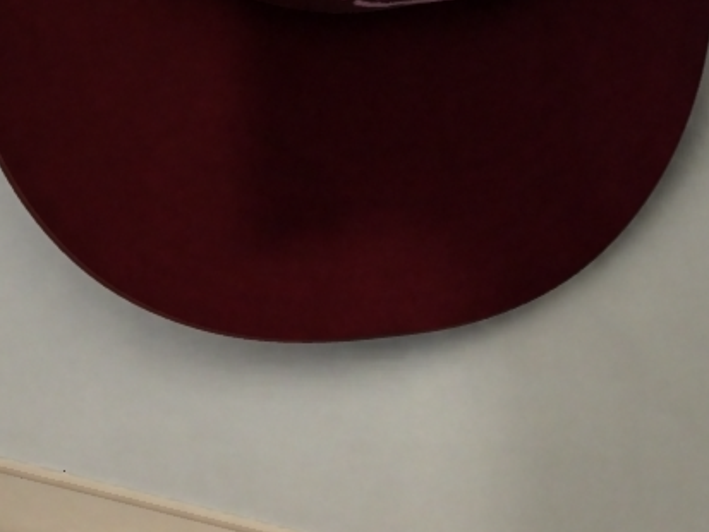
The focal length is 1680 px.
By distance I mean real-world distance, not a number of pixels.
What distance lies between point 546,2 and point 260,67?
7.0 cm

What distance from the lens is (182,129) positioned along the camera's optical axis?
1.169 ft

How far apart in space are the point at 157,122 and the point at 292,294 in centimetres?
5.2

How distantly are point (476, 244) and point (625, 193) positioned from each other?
1.65 inches

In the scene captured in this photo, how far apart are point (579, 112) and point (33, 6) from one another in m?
0.129

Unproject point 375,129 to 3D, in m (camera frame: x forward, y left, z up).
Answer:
(0.369, -0.005, 0.030)

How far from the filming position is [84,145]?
13.88 inches

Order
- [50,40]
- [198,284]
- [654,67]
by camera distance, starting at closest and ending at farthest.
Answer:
[50,40] < [198,284] < [654,67]

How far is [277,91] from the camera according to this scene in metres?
0.359

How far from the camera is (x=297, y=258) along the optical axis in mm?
375

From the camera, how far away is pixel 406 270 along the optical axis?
38.6cm

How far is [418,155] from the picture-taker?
0.376m

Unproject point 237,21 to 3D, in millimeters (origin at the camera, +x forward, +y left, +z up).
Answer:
(353, 24, 51)

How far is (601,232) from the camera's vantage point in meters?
0.406

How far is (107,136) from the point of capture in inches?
13.90

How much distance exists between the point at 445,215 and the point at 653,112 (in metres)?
0.060

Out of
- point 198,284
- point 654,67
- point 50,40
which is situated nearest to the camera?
point 50,40

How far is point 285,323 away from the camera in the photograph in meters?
0.380

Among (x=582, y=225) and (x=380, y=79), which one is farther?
(x=582, y=225)

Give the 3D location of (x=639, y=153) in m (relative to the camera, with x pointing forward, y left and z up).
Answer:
(0.406, -0.068, 0.027)

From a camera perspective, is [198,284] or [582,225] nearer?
[198,284]

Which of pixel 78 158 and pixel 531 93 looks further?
pixel 531 93

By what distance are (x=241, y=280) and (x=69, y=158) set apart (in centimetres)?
4.8
